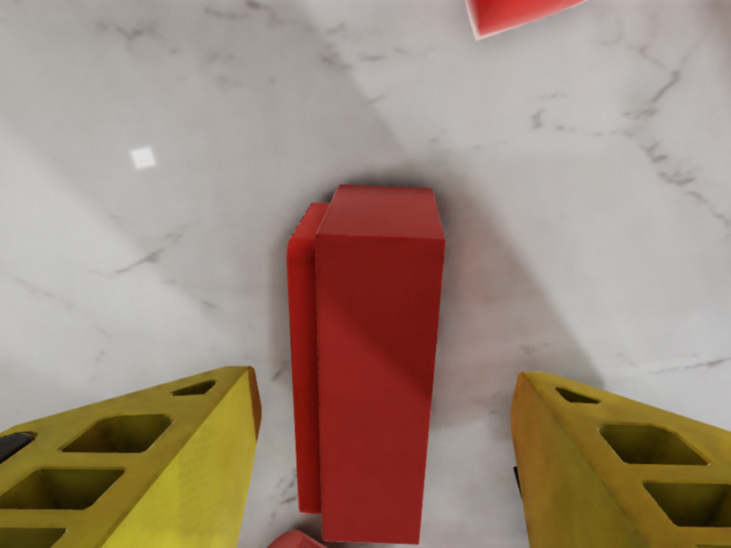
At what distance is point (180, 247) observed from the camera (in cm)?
11.0

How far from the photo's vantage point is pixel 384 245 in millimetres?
73

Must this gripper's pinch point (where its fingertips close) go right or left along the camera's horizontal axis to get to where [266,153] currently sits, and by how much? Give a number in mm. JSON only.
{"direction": "left", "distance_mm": 24}

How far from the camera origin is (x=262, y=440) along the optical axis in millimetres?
130

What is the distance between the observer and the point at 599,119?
9.4 centimetres

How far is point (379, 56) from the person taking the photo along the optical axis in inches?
3.62

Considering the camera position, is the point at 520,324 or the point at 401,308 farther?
the point at 520,324

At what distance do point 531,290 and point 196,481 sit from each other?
76mm

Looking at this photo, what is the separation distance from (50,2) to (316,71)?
0.048m

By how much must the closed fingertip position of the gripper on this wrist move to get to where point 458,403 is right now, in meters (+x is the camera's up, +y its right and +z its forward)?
(-0.011, 0.019, 0.023)

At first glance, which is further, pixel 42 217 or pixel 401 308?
pixel 42 217

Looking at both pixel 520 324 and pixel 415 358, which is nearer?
pixel 415 358

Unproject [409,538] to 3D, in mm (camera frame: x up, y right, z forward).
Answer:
(-51, 9, 97)

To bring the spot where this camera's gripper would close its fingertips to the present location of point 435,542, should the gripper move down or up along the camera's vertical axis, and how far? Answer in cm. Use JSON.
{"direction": "down", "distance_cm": 5.6}

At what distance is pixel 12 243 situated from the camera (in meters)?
0.112

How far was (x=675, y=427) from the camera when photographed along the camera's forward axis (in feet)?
0.221

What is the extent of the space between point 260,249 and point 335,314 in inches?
1.46

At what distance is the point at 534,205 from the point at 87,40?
0.296 ft

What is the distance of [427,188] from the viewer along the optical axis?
0.328 ft

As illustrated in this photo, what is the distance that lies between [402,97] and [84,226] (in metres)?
0.072

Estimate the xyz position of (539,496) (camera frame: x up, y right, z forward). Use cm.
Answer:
(-3.6, 2.8, 7.9)

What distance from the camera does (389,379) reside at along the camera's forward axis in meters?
0.082

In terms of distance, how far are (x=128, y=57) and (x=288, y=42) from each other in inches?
1.17

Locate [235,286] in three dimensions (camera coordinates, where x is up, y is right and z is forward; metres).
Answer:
(-0.003, -0.029, 0.113)

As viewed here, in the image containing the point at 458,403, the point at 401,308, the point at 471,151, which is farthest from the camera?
the point at 458,403

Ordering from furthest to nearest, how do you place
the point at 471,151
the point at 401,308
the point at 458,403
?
the point at 458,403
the point at 471,151
the point at 401,308

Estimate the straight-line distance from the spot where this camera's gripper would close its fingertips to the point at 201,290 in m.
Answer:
0.046
